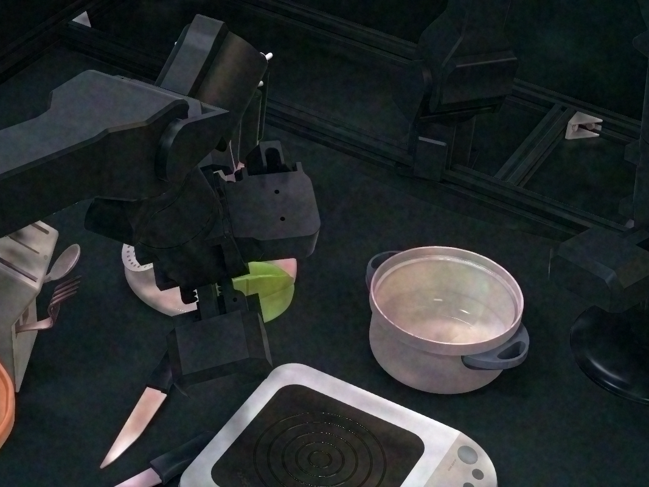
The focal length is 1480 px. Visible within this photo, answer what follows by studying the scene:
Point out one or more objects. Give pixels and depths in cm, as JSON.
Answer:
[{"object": "toy fork", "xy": [56, 300], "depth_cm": 101.9}, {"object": "toy spoon", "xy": [56, 271], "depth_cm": 107.3}, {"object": "toy pot", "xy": [456, 319], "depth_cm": 116.4}, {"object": "toy kitchen knife", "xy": [157, 395], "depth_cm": 106.4}]

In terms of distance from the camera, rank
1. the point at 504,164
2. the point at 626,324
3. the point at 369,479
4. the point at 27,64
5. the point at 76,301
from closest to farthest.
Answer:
the point at 369,479, the point at 626,324, the point at 76,301, the point at 504,164, the point at 27,64

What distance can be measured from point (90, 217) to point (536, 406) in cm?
40.4

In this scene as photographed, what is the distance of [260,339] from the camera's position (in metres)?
0.932

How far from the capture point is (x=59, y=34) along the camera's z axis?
57.43 inches

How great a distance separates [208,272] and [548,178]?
1.606ft

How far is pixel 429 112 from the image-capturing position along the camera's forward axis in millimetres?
1277

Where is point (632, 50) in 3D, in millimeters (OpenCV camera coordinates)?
(301, -188, 1445)

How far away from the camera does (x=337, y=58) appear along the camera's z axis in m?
1.477

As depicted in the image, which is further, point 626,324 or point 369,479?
point 626,324

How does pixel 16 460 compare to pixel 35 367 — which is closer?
pixel 16 460

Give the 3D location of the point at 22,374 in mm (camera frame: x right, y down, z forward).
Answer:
(-219, 95, 1069)

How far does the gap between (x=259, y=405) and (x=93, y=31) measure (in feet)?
1.820

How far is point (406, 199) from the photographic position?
4.240 feet

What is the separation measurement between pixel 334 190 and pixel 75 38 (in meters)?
0.329

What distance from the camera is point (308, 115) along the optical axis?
4.461 feet

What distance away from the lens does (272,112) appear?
1.361 m

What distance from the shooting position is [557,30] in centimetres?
149.4
